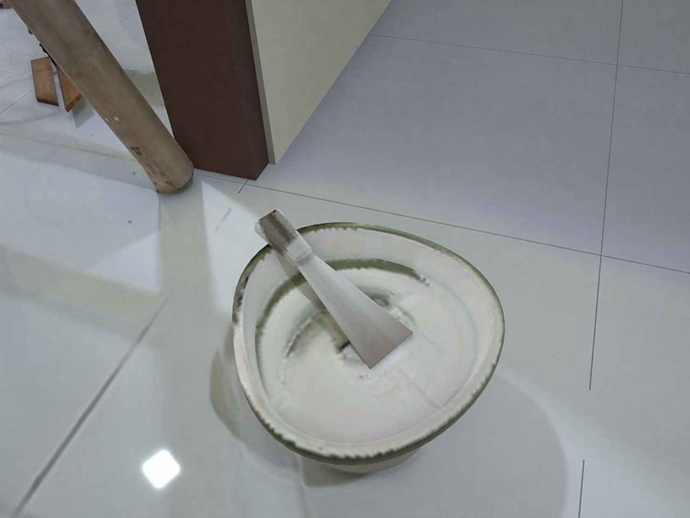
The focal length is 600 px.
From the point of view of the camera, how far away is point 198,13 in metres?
0.722

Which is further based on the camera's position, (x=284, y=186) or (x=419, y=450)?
(x=284, y=186)

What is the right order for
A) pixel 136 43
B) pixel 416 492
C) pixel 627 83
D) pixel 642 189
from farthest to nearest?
pixel 136 43, pixel 627 83, pixel 642 189, pixel 416 492

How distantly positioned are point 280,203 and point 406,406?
0.428 meters

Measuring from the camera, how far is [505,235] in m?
0.795

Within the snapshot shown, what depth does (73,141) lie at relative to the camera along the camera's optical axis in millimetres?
986

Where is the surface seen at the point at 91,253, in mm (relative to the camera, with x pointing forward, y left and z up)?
(802, 337, 7)

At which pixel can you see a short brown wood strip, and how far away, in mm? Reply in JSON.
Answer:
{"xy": [42, 82], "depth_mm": 1106}

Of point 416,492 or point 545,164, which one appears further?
point 545,164

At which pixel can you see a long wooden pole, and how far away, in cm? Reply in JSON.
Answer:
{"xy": [94, 63], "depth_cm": 68.5}

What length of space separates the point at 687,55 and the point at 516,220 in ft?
1.910

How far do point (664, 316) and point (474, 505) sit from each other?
1.073 ft

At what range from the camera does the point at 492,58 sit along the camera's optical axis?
1121 millimetres

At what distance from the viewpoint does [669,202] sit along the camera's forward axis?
82.7 cm

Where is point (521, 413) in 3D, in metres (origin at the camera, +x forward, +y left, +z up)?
(0.616, -0.179, -0.157)

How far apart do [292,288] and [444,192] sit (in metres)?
0.345

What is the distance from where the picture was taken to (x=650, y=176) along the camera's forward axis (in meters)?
0.868

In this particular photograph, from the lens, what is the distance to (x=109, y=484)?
580 millimetres

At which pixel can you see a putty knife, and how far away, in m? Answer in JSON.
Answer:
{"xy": [371, 345], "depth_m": 0.545}

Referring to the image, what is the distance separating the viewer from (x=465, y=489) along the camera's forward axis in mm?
564
